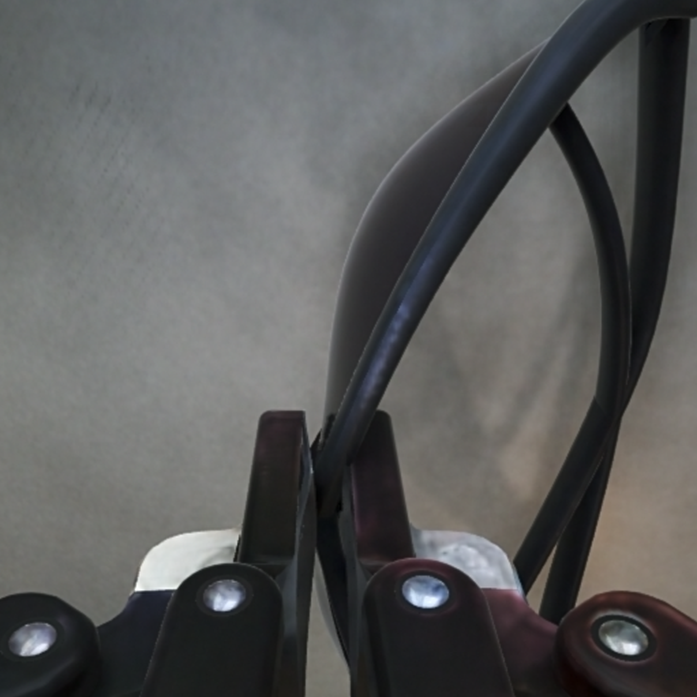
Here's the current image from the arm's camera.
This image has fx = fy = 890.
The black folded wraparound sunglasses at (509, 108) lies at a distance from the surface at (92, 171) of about 10.0 cm.
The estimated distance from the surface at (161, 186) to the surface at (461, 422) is 7.6 cm.
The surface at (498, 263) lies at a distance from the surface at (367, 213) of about 4.6 cm.
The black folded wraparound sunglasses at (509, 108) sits 10.4 cm from the camera.
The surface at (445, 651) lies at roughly 8.3 cm from the camera.
